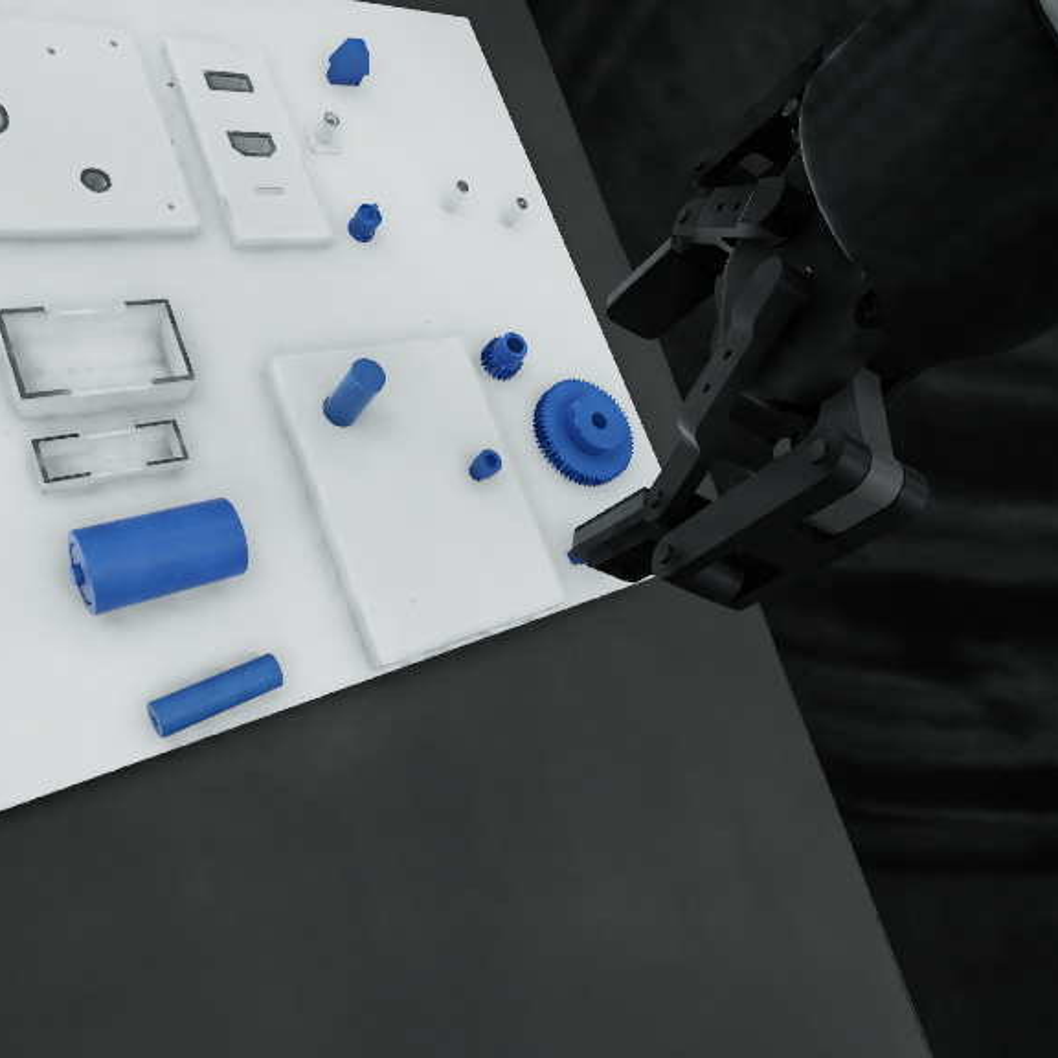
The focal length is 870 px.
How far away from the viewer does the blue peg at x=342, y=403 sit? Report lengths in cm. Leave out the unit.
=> 38.8
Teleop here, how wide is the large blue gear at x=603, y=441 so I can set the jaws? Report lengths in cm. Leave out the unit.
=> 6.2
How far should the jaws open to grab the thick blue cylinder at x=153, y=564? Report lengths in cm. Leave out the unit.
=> 3.2
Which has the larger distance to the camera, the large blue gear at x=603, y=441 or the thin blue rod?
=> large blue gear
